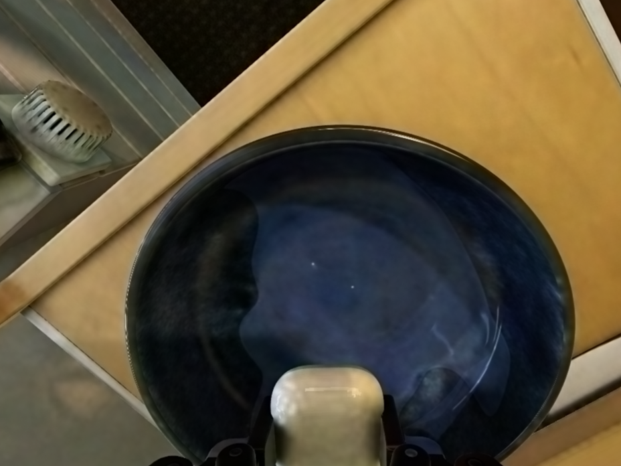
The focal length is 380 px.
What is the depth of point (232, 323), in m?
0.21
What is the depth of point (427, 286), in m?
0.21
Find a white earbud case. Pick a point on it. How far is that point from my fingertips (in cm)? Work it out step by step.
Where the fingertips would meet: pixel (329, 413), depth ≈ 16.5 cm
White earbud case: pixel (339, 434), depth ≈ 14.0 cm
Forward = object depth − fingertip depth = 14.0 − 16.5 = -2.5 cm
Right of the fingertips ≈ 0.5 cm
Down from the fingertips ≈ -0.6 cm
Total distance = √(forward² + right² + down²) = √((-2.5)² + 0.5² + (-0.6)²) = 2.6 cm
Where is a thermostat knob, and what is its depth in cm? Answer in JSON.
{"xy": [83, 130], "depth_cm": 30.2}
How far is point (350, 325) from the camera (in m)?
0.21
